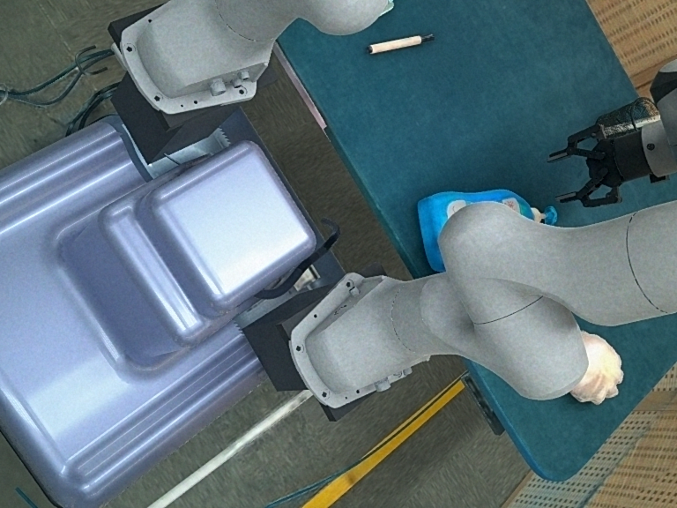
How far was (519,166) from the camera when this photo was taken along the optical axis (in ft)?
4.77

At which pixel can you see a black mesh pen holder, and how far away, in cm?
(604,120), 158.0 cm

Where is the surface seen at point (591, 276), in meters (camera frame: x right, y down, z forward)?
(0.259, 0.023, 0.792)

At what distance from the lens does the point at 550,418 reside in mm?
1382

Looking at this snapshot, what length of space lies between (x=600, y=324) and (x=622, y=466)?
133.9cm

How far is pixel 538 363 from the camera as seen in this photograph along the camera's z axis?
89.4 cm

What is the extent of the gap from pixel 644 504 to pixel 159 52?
4.903ft

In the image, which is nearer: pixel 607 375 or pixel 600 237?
pixel 600 237

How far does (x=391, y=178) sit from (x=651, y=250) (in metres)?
0.62

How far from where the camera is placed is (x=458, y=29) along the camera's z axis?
144.3 centimetres

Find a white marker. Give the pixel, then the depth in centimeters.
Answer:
(398, 45), 135.3 centimeters

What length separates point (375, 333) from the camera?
110.4 cm

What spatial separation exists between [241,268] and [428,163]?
417 mm

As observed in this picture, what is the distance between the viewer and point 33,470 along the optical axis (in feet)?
4.72

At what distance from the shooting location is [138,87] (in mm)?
1113

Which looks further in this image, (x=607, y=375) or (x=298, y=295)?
(x=298, y=295)

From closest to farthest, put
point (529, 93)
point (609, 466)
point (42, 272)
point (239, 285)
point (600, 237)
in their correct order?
point (600, 237)
point (239, 285)
point (42, 272)
point (529, 93)
point (609, 466)

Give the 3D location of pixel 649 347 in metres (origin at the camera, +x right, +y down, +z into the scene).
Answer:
(0.614, 0.184, 1.528)

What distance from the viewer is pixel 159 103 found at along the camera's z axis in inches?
44.06
